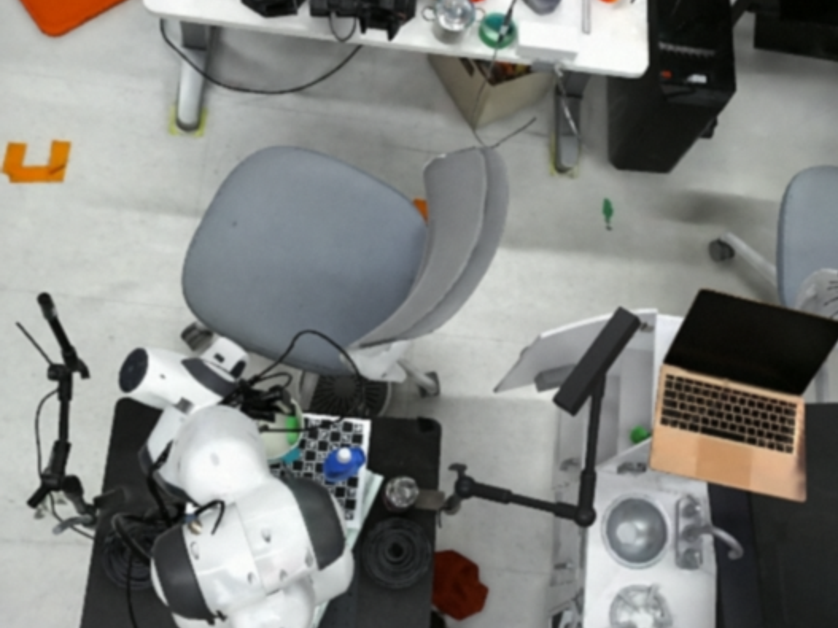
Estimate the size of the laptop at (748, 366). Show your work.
True span ≈ 36.6 cm
Opposite edges: (720, 484), (764, 302)
Span in the image = √((764 - 720)² + (484 - 302)²) = 187 px
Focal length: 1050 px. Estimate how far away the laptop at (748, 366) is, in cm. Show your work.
Distance from the camera = focal length × true span / span in the image = 1050 × 36.6 / 187 = 205.5 cm
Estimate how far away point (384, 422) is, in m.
2.004
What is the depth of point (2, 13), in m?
2.929
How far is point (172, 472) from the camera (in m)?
1.325
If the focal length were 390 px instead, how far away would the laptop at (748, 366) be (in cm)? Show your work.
Distance from the camera = focal length × true span / span in the image = 390 × 36.6 / 187 = 76.3 cm
